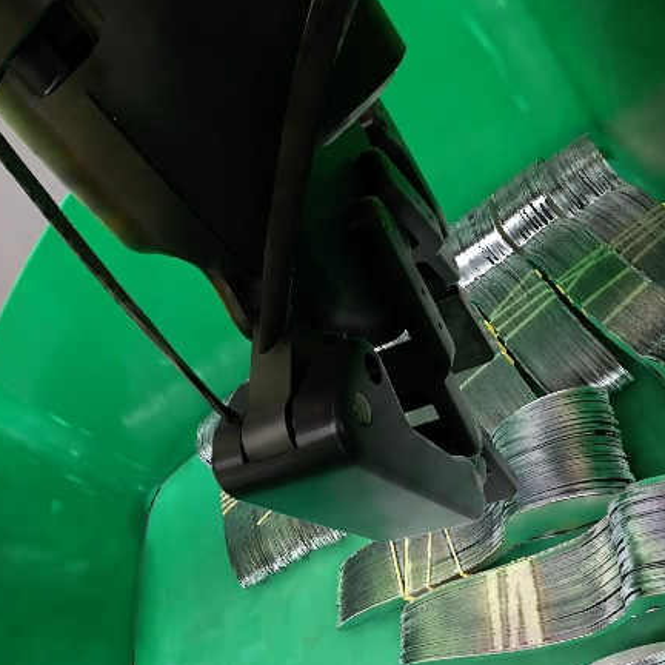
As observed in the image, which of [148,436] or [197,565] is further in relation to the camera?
[148,436]

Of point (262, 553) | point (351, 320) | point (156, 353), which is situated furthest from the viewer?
point (156, 353)

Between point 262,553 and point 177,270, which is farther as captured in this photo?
point 177,270

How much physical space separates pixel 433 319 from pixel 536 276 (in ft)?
0.65

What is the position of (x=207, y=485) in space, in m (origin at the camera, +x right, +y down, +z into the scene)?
(-0.125, 0.145, 0.482)

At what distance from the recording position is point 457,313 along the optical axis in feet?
0.59

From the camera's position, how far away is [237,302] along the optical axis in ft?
0.30

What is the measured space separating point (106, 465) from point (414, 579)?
42.3 centimetres

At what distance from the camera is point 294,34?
71mm

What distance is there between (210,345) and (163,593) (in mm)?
240

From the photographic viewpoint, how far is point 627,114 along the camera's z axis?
23.5 cm

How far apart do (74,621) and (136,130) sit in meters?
0.50

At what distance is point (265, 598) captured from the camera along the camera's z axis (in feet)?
1.08

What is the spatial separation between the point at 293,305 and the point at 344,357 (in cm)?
1.6

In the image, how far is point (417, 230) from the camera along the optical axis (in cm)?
14.3

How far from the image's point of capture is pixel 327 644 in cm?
26.7

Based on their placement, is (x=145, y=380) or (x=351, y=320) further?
(x=145, y=380)

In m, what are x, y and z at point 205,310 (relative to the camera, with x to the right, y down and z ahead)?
(-0.106, -0.019, 0.427)

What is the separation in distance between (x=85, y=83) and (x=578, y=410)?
0.20 m

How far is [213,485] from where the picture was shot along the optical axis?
47.2cm

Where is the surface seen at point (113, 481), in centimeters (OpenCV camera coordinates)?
(-25.2, 15.9, 53.7)

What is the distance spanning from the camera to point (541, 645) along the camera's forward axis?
0.16 meters

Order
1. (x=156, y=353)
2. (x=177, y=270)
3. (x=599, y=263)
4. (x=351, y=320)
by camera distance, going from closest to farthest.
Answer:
(x=351, y=320) < (x=599, y=263) < (x=177, y=270) < (x=156, y=353)
